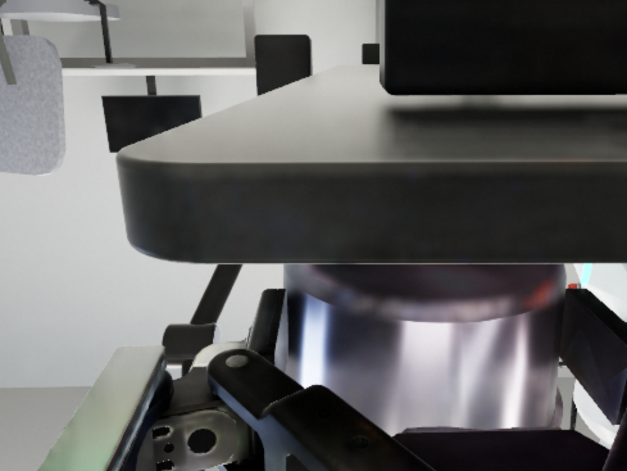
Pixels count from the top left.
**Question:** How far away from the viewer does the point at 571,348 sit?
**Answer:** 14.8 centimeters

**Question:** Give me the depth of the point at 235,239.
**Answer:** 8.2 centimeters

**Question:** Is the point at 519,380 further back in the scene than the point at 105,428?
**Answer:** yes

**Question:** Not the pixel distance, the real one: how far is the point at 146,172 from the point at 519,380?
**Answer:** 10.6 centimeters

**Question:** I need the actual distance from the point at 235,239 to the point at 471,59, not the on-screen one.
**Answer:** 9.9 centimeters

**Question:** I'm checking: the point at 445,247 further than 4.5 centimeters from the camera?
**Answer:** yes

**Question:** What's the camera's distance to the point at 146,172?
**Answer:** 8.2 centimeters

